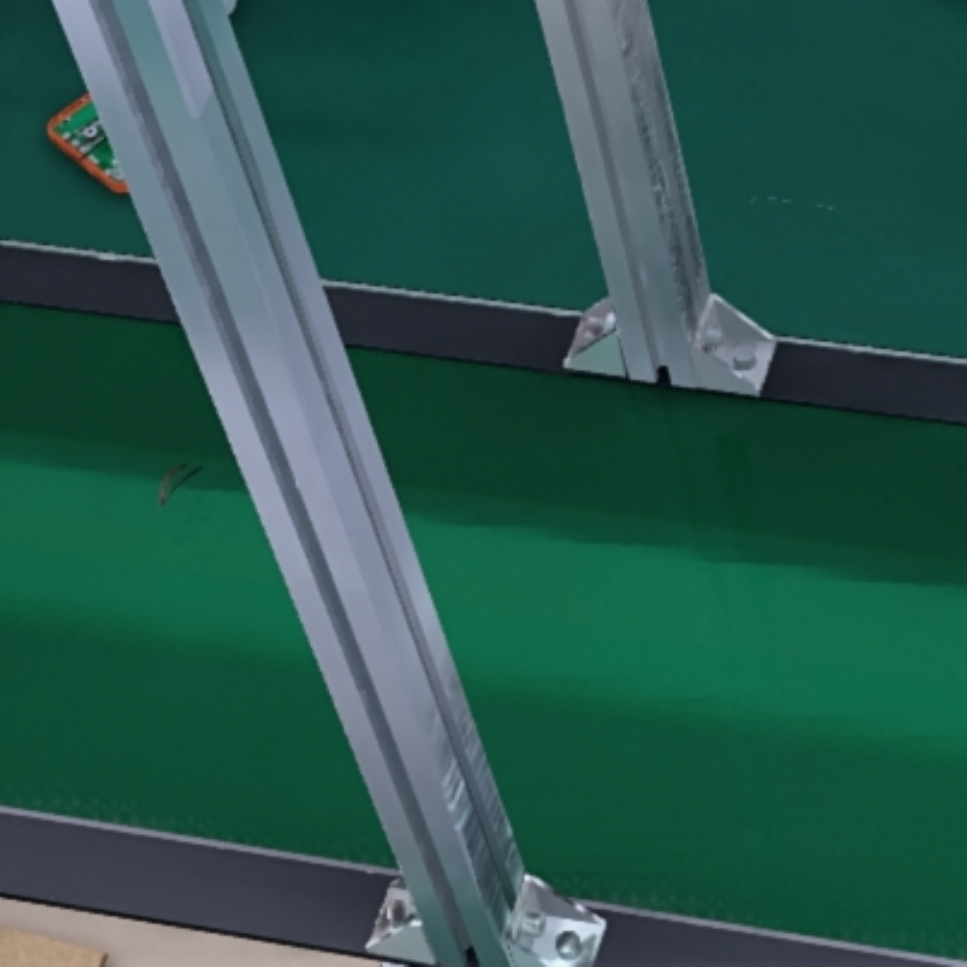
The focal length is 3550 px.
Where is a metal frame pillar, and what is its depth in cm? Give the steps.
Location: (655, 299)
Endpoints: (577, 166), (678, 140)
Apparent span = √((678 − 577)² + (166 − 140)²) = 104 px
Real span ≈ 5.5 cm
Depth = focal length × real span ÷ apparent span = 3550 × 5.5 ÷ 104 = 187.7 cm
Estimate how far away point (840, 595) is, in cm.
181.1
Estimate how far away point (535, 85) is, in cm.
205.6
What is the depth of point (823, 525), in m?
1.84
